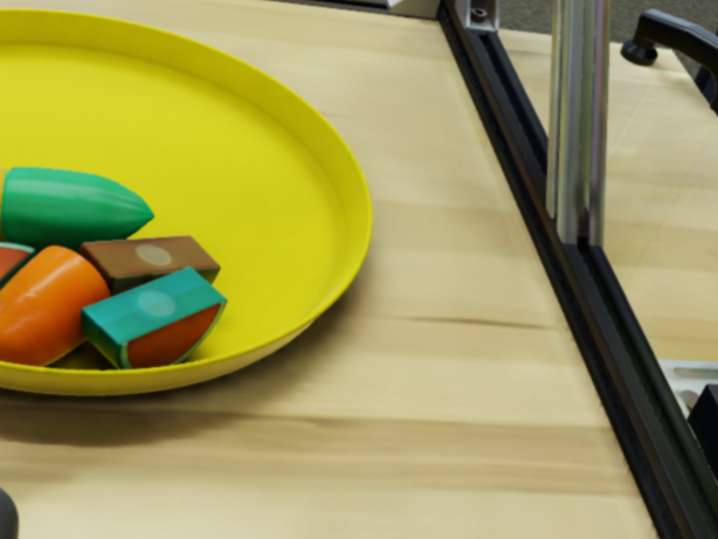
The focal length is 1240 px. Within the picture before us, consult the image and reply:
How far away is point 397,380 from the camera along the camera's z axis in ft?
1.581

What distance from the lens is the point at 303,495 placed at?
0.425 meters

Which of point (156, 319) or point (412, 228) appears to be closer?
point (156, 319)

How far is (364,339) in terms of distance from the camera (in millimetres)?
496

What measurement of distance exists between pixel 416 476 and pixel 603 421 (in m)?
0.090

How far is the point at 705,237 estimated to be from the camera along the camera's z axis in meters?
0.615

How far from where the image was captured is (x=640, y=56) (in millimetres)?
746

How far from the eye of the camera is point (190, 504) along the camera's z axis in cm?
41.0

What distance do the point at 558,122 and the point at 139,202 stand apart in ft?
0.663

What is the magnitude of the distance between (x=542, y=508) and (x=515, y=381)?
66 mm

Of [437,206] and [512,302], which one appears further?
[437,206]

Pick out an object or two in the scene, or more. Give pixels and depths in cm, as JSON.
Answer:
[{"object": "teal toy block", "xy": [174, 329], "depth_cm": 43.6}]

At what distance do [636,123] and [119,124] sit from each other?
289 millimetres

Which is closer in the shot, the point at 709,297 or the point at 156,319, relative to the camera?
the point at 156,319

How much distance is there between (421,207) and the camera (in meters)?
0.580

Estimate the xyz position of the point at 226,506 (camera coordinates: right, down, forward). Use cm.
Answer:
(-4.4, 8.0, 41.3)

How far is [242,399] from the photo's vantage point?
45.5 cm

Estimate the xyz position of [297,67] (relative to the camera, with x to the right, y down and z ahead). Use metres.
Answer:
(-0.032, -0.106, 0.656)
